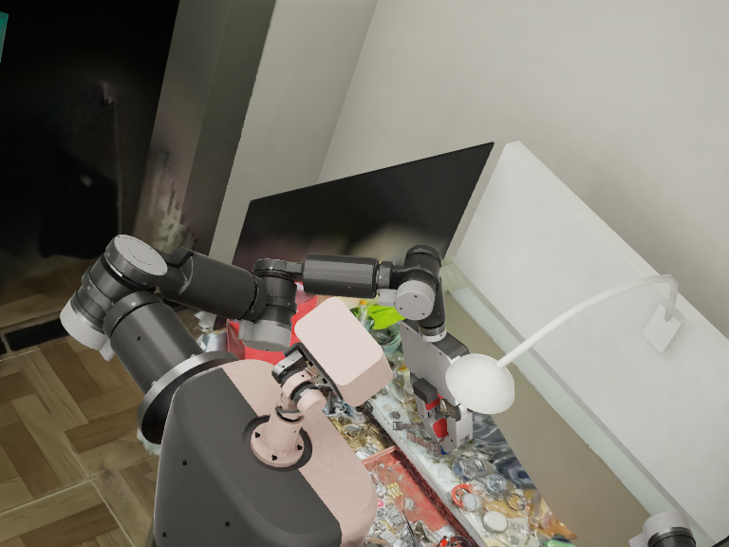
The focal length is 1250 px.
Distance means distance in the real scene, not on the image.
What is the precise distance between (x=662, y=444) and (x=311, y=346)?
1.134 metres

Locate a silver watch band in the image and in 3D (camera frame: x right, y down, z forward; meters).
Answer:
(422, 442), at (0.106, 0.306, 2.276)

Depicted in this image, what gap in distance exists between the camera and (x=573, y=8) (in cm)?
280.0

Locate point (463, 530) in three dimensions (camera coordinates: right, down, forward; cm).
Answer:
(18.1, 46.9, 228.9)

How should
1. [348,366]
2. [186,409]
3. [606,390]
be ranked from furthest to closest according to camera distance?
[606,390]
[186,409]
[348,366]

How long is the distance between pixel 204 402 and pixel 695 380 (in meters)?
1.078

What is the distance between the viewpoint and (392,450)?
235.6 centimetres

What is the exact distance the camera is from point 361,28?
3.343 metres

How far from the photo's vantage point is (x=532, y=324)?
2603 mm

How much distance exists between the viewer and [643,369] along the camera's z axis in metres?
2.397

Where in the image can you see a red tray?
[422, 499]

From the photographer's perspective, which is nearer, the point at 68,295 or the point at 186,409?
the point at 186,409

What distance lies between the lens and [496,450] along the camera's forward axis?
2348mm

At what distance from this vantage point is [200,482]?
5.127 ft

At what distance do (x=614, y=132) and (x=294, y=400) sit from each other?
152.2 cm

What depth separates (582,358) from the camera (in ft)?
8.249

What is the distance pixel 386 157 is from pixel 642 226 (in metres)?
0.872

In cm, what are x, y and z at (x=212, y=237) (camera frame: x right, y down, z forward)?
(-43.6, -10.2, 358.5)

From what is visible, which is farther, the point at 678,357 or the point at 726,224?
the point at 726,224
